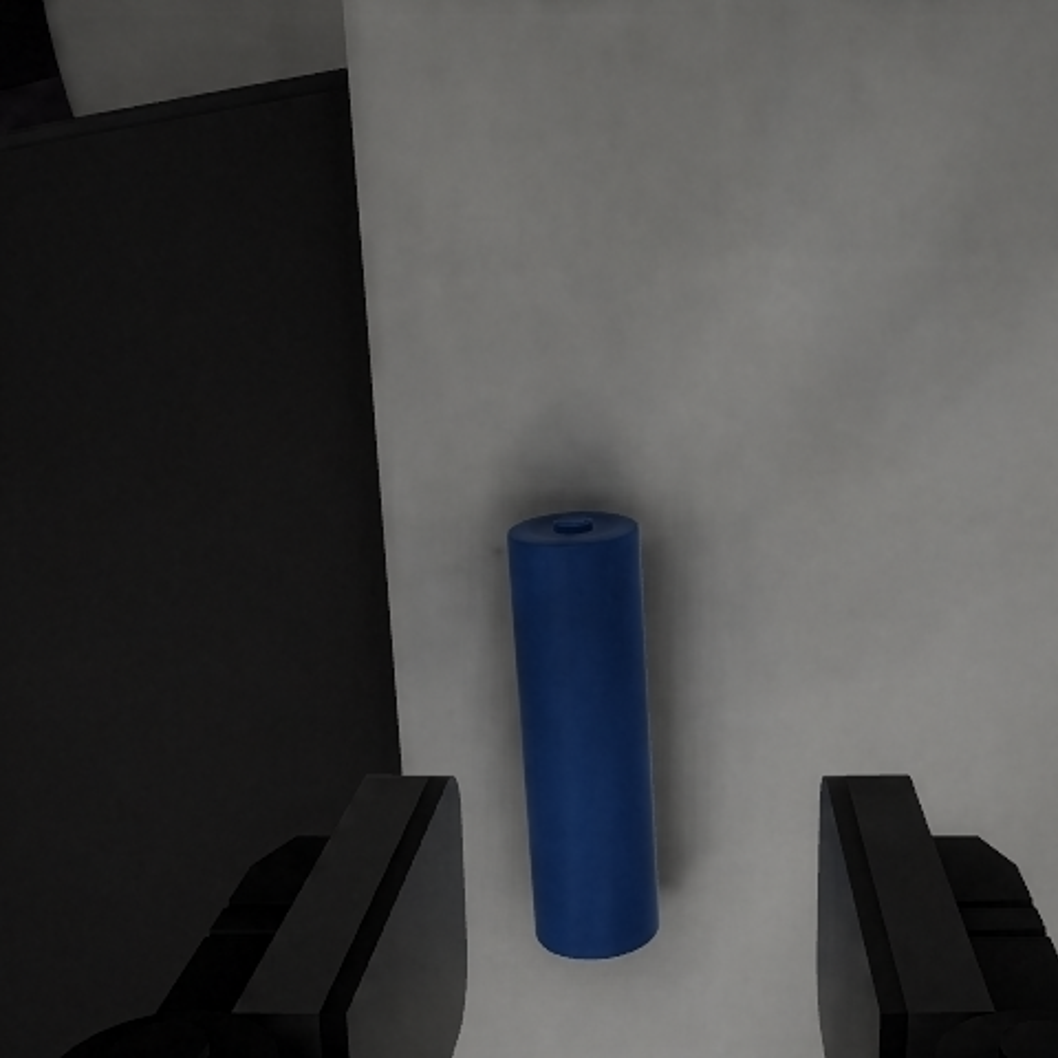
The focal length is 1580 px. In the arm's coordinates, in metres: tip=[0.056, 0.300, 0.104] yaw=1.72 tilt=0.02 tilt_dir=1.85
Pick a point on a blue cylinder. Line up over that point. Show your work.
Blue cylinder: pixel (583, 790)
Where the gripper would land: (651, 645)
Gap right in the image ≈ -0.008 m
Gap up in the image ≈ -0.011 m
Image right, in the arm's axes = (cos(yaw), sin(yaw)) = (cos(1.72), sin(1.72)) = (-0.149, 0.989)
Image up, in the arm's axes = (-sin(yaw), cos(yaw)) = (-0.989, -0.149)
Move = gap right × image right + gap up × image up = -0.008 × (-0.149, 0.989) + (-0.011) × (-0.989, -0.149) = (0.012, -0.006) m
New position = tip + move = (0.056, 0.300) + (0.012, -0.006) = (0.068, 0.294) m
Distance to move = √(0.012² + (-0.006)²) = 0.013 m
Lined up to begin with (within 0.02 m)? 0.013 < 0.02, so yes
